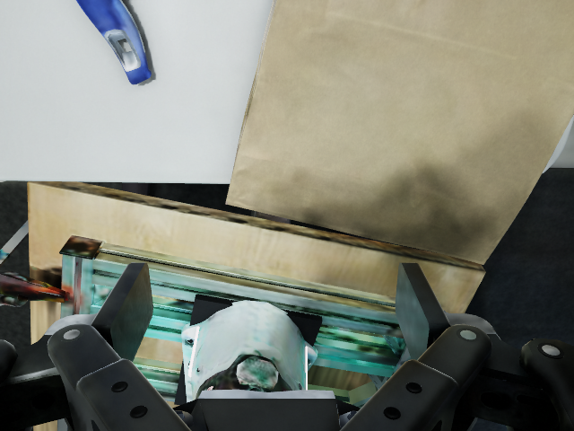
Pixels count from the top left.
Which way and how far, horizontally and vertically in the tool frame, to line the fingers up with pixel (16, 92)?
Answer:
left 21.4 centimetres, up 2.7 centimetres
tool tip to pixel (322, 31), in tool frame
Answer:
right 3.1 centimetres, up 7.3 centimetres, forward 22.9 centimetres
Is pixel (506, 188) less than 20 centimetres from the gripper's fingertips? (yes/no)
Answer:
no
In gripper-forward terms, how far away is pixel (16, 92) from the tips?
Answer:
about 23.9 centimetres
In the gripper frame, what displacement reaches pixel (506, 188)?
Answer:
right 19.2 centimetres, down 5.2 centimetres, forward 22.9 centimetres
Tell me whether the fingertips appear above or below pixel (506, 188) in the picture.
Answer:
below
